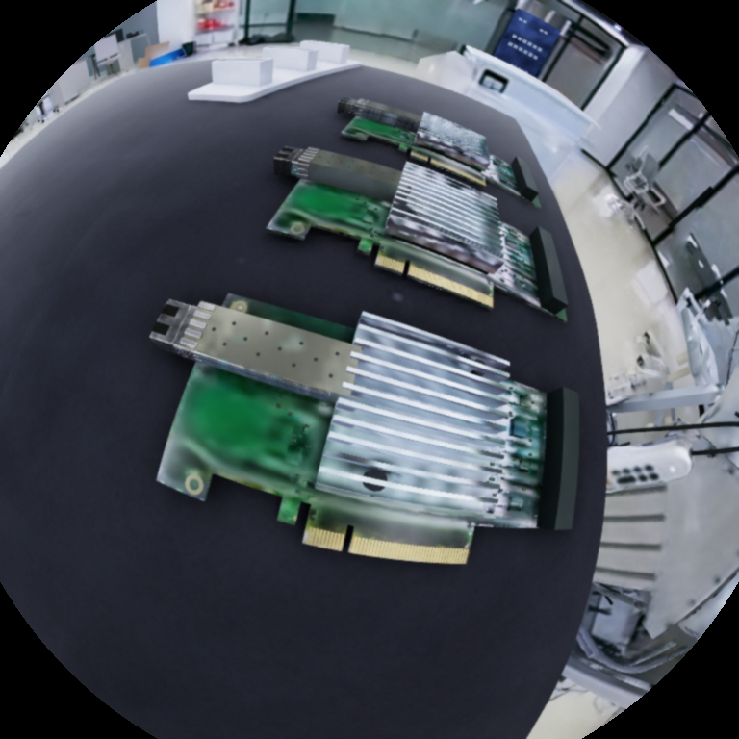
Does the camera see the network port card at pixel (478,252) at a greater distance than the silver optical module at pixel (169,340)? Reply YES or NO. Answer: YES.
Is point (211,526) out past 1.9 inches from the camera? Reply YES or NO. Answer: YES.
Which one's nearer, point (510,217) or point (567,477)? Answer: point (567,477)
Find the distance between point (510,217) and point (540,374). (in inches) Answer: 4.0
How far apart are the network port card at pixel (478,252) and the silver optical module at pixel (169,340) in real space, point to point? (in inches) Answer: 4.5
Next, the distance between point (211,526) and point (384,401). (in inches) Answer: 2.5
